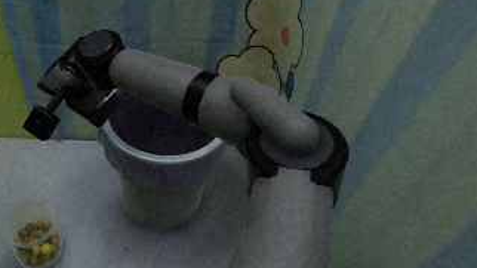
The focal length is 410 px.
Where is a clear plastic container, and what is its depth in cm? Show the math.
Location: (36, 230)
Opposite edges: (4, 225), (56, 225)
Size in pixels = 56 - 4 = 52 px
Actual size ≈ 10.3 cm
Distance from the camera = focal length · actual size / size in pixels = 410 · 10.3 / 52 = 81.2 cm
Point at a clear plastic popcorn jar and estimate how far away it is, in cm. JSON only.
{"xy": [39, 259], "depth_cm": 84.4}
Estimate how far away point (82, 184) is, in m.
1.038
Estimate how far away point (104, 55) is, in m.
0.502
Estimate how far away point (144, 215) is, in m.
0.927
